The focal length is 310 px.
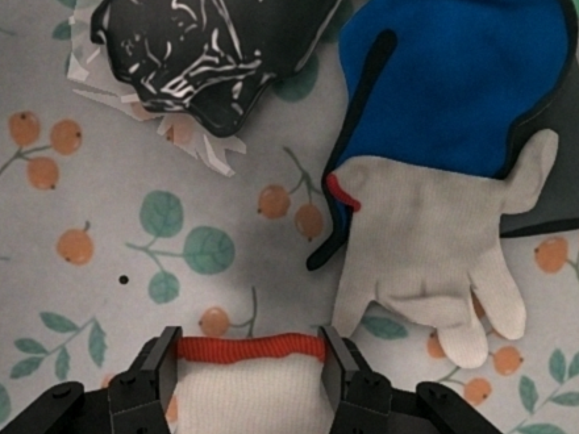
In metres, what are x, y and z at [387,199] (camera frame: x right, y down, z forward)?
(0.056, -0.010, 0.195)

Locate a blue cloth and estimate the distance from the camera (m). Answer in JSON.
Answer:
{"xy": [513, 38], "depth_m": 0.192}

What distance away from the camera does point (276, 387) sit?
133 millimetres

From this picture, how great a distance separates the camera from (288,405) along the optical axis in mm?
134

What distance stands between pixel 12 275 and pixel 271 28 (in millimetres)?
229

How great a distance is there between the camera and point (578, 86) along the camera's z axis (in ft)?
0.70

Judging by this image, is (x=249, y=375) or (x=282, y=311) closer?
(x=249, y=375)

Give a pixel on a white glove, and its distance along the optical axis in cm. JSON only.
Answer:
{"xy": [429, 276], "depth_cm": 20.9}

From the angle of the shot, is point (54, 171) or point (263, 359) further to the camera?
point (54, 171)

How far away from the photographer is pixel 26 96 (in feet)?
0.58

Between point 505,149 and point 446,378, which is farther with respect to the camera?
point 446,378

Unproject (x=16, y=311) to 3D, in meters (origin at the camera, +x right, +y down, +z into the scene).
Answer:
(-0.187, 0.064, 0.187)

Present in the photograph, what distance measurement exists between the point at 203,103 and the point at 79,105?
8.2cm

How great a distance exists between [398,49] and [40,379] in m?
0.32

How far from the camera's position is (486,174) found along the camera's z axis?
0.20m

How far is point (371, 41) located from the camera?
0.19 m

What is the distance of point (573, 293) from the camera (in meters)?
0.23

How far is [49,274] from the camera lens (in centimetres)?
18.8

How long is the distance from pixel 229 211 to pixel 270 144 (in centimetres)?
5.0
